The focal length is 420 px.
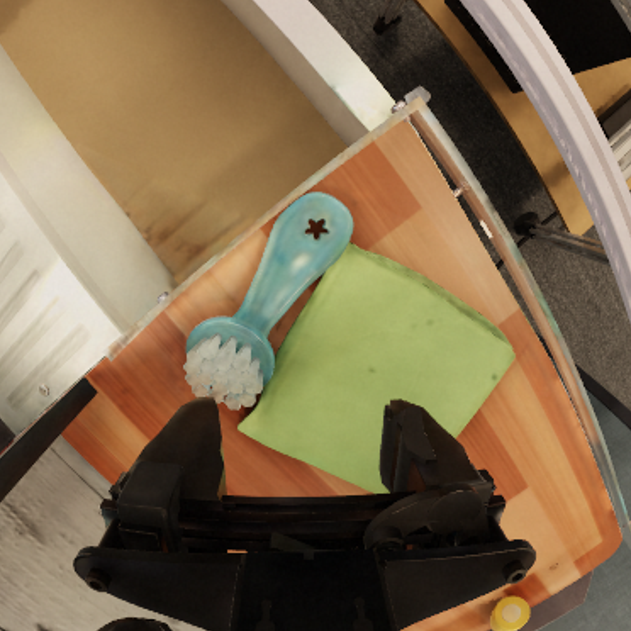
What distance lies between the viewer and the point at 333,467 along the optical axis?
0.676ft

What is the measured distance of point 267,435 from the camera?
0.198m

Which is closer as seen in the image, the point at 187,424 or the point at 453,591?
the point at 453,591

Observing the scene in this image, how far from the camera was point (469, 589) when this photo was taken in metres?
0.074

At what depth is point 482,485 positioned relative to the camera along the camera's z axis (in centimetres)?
8.5

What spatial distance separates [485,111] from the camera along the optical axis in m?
0.625

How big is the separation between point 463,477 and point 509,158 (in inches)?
28.08

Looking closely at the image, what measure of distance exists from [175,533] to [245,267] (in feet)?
0.384

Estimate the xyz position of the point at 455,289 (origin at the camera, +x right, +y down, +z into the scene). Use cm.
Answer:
(6.3, -1.1, 18.1)

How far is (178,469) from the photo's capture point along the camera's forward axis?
92 mm

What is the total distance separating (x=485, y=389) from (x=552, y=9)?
14.04 inches

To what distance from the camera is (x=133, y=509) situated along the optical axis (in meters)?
0.077

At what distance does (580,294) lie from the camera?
2.426 ft

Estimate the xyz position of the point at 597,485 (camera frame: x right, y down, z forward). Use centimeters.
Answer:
(19.6, 12.2, 23.0)

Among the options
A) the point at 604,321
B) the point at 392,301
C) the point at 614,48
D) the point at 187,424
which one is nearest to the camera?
the point at 187,424

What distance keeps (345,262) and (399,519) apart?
0.113 m

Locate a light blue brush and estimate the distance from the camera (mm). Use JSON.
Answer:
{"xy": [212, 350], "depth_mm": 159}

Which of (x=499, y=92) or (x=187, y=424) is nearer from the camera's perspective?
(x=187, y=424)
